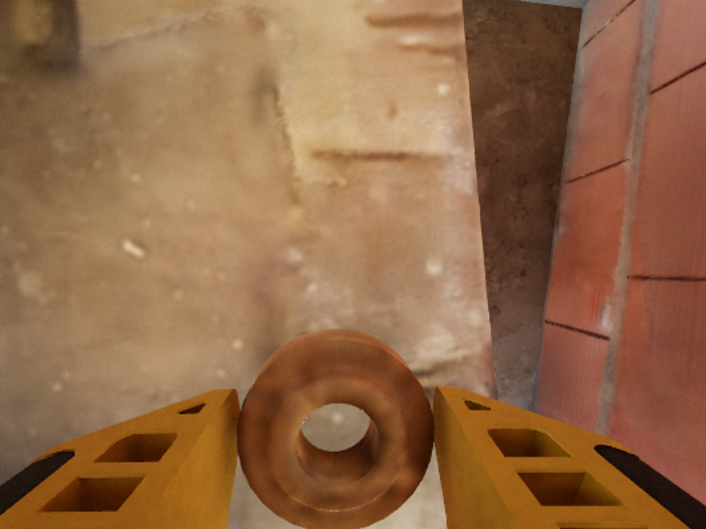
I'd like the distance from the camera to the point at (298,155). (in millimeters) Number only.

113

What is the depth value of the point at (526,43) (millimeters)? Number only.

819

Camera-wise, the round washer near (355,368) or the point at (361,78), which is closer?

round washer near (355,368)

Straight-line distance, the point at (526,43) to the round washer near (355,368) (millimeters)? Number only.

972

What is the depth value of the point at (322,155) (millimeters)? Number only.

114

